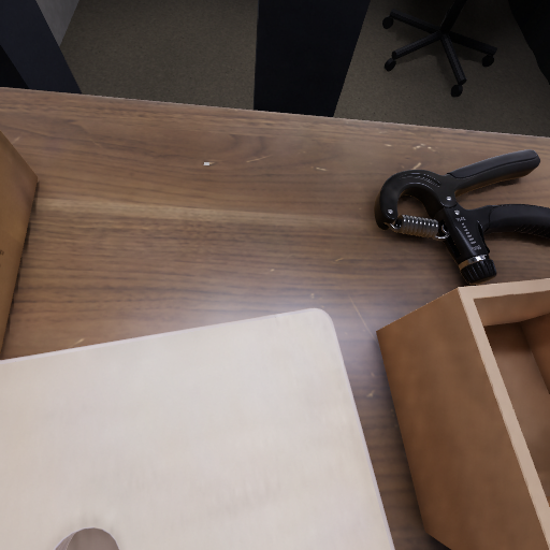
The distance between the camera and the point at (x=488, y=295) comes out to one hundred thirty-seven millimetres.
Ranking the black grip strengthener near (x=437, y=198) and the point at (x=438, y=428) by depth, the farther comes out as the black grip strengthener near (x=437, y=198).
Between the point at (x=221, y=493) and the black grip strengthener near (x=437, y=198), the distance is two hundred forty-four millimetres.
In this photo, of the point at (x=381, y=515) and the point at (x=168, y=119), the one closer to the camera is the point at (x=381, y=515).
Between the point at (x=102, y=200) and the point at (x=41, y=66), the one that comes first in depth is the point at (x=102, y=200).
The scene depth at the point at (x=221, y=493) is eighty-three millimetres.
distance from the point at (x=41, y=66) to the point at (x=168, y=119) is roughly four hundred sixty millimetres
